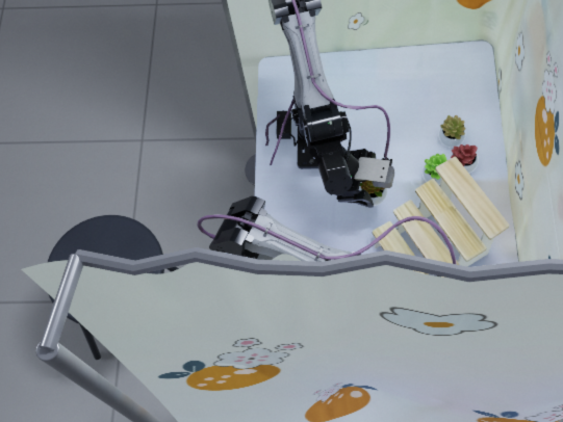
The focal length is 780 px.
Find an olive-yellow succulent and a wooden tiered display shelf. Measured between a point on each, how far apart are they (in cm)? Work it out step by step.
Olive-yellow succulent: at (451, 128), depth ≈ 181.5 cm
Wooden tiered display shelf: at (442, 204), depth ≈ 166.7 cm
Difference in the image plane ≈ 19.0 cm
Depth difference = 181.5 - 166.7 = 14.8 cm
Straight-line distance = sqrt(difference in the image plane^2 + depth difference^2) = sqrt(19.0^2 + 14.8^2) = 24.1 cm
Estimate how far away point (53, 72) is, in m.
2.901
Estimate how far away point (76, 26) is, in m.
2.979
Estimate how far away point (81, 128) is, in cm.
280.2
